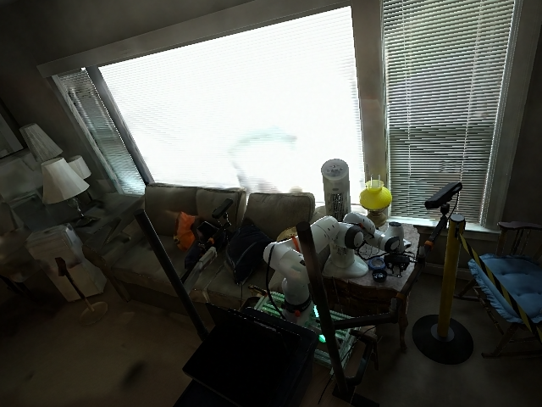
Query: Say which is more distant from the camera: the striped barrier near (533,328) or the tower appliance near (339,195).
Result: tower appliance
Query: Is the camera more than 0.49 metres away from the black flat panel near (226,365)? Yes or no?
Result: yes
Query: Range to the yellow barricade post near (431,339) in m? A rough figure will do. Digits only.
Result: 2.0
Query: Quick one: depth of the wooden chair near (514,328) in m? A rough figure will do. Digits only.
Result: 1.7
